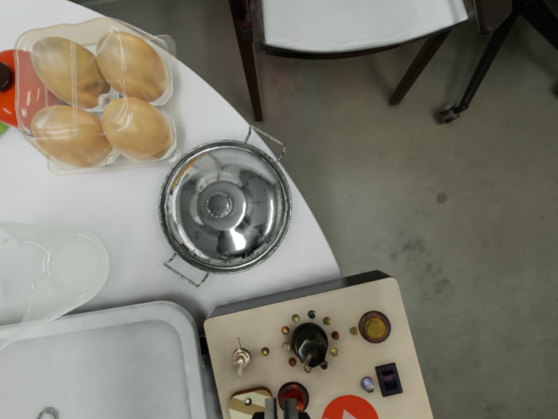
Distance from camera: which is greater, the office chair seen at (530, 8) or the steel pot seen at (176, 250)?
office chair
Distance from camera: which is greater, pixel (162, 18) or pixel (243, 221)?
pixel (162, 18)
Distance from camera: which is greater, pixel (267, 310) or pixel (297, 257)?
pixel (297, 257)
